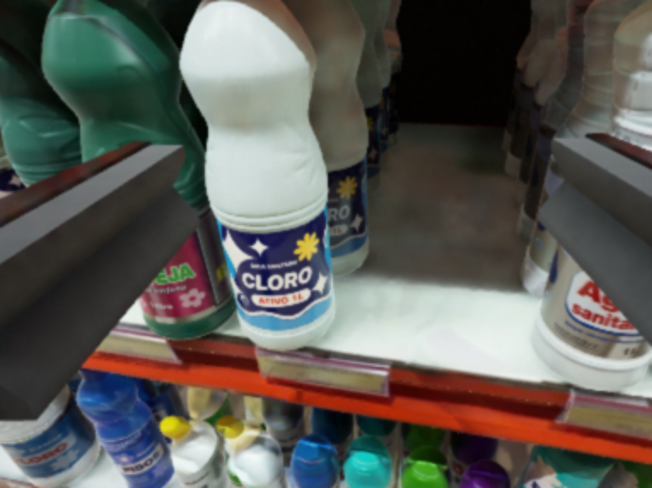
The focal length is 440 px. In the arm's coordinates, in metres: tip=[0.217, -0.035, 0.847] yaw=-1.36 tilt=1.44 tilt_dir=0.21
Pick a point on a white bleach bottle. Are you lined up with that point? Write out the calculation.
White bleach bottle: pixel (270, 81)
Spot straight below the gripper: below the image
Error right in the image ≈ -0.048 m
Error up in the image ≈ 0.128 m
Image right, in the arm's axes = (cos(yaw), sin(yaw)) = (cos(-1.36), sin(-1.36)) = (0.209, -0.978)
Image up, in the arm's axes = (-sin(yaw), cos(yaw)) = (0.978, 0.209)
Move = error right × image right + error up × image up = -0.048 × (0.209, -0.978) + 0.128 × (0.978, 0.209) = (0.115, 0.074) m
Target = tip + move = (0.217, -0.035) + (0.115, 0.074) = (0.332, 0.039) m
Distance to move = √(0.115² + 0.074²) = 0.137 m
Lined up (within 0.02 m)? 0.137 ≥ 0.02, so no
